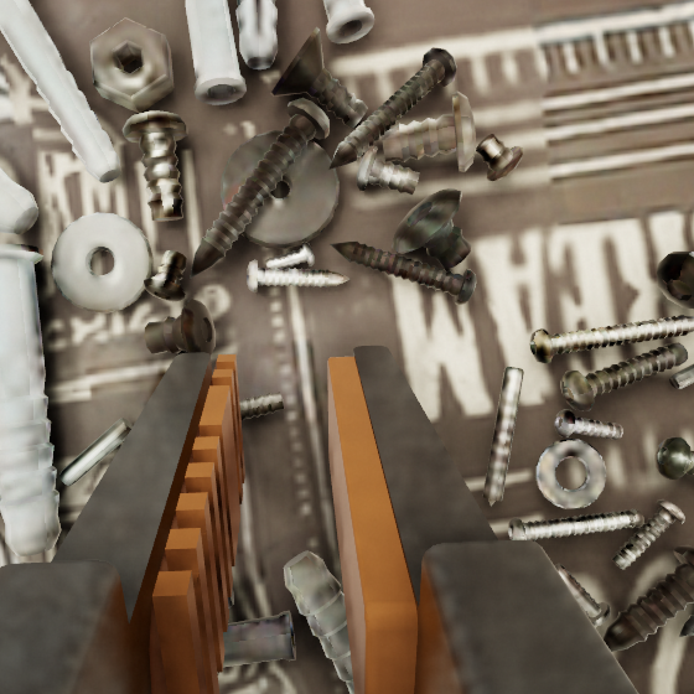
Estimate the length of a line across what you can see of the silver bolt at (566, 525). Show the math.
Real size: about 1.8 cm
Edges: (508, 530), (644, 519)
Apparent size = sqrt((644 - 508)^2 + (530 - 519)^2) = 136 px
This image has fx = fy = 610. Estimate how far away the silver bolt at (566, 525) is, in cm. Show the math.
Depth = focal length * real size / apparent size = 610 * 1.8 / 136 = 8.1 cm
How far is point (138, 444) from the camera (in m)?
0.05
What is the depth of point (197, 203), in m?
0.09
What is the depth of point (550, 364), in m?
0.09
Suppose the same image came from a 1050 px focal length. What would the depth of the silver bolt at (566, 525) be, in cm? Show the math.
Depth = focal length * real size / apparent size = 1050 * 1.8 / 136 = 13.9 cm
